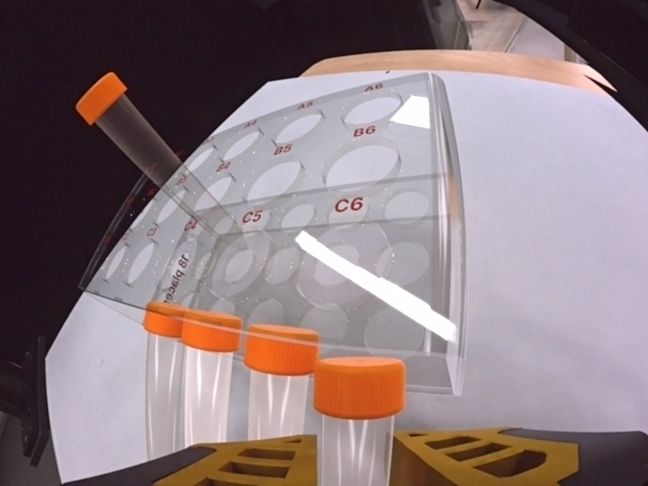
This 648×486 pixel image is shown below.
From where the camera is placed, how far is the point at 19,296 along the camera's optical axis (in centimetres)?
66.4

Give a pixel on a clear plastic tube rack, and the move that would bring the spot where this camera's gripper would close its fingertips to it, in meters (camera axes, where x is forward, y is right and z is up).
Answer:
(397,271), offset (-0.028, 0.003, 0.055)

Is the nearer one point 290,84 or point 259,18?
point 290,84

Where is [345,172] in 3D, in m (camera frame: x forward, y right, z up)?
(0.178, 0.014, 0.044)

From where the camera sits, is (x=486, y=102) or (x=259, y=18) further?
(x=259, y=18)

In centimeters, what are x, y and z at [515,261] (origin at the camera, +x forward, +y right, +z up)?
(10.2, 7.9, -0.8)

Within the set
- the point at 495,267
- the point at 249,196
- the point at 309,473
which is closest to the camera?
the point at 309,473

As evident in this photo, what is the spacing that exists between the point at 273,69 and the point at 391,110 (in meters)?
1.045

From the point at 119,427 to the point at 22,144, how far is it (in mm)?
1022

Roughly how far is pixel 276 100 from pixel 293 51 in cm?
107.0

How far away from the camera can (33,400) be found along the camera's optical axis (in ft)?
0.658

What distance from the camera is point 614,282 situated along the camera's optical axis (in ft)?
0.245

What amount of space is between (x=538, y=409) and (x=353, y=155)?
0.171 meters

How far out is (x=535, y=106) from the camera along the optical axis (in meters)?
0.139

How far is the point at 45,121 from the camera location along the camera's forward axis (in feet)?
1.877

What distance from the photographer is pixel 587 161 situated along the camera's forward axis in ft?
0.344

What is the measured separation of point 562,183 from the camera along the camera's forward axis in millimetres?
107

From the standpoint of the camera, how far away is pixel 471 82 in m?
0.178
